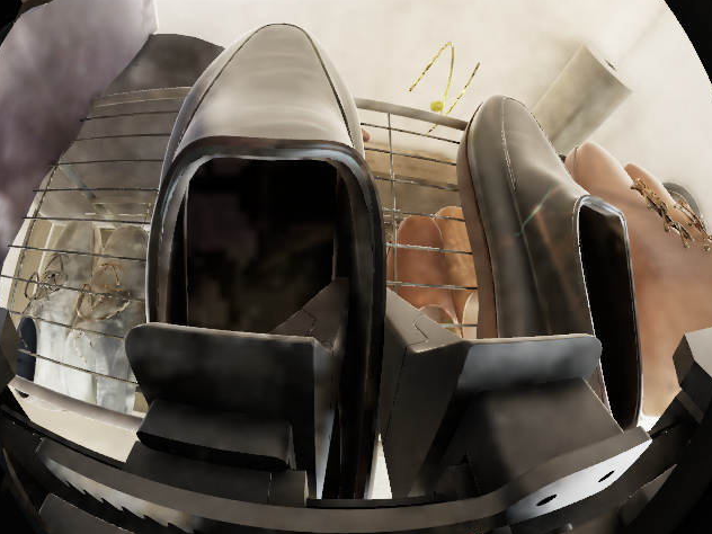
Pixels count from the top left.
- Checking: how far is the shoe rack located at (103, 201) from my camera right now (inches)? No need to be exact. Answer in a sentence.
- The camera sees the shoe rack located at (103, 201) at a depth of 15 in.
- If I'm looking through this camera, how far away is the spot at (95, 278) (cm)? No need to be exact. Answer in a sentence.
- The distance between the lens and the spot at (95, 278) is 30 cm.
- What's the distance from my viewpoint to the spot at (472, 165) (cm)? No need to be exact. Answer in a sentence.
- The distance from the camera to the spot at (472, 165) is 22 cm.
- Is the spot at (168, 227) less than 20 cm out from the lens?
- Yes.
